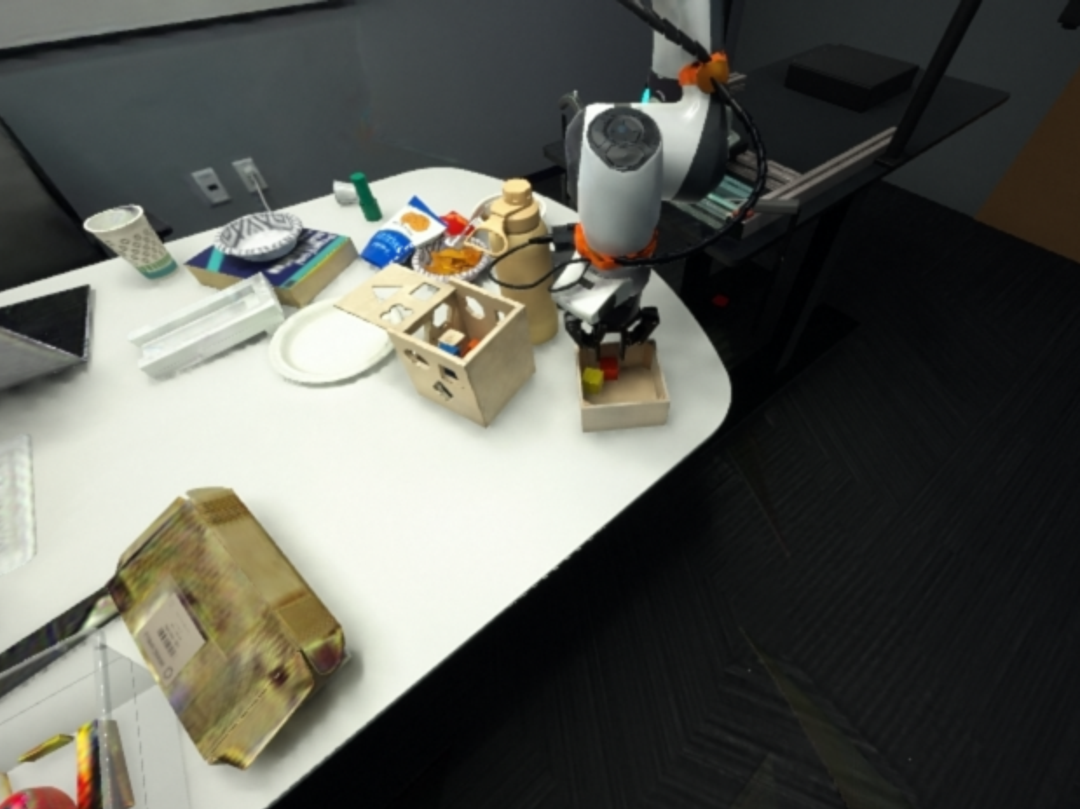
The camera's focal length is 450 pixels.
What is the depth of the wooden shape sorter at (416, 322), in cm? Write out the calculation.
True span ≈ 29.3 cm
Opposite edges: (352, 290), (528, 378)
Span in the image = √((528 − 352)² + (378 − 290)²) = 197 px
Depth = focal length × true span ÷ span in the image = 450 × 29.3 ÷ 197 = 66.9 cm
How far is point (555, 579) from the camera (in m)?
1.285
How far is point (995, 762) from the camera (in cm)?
104.7
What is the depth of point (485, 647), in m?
1.179
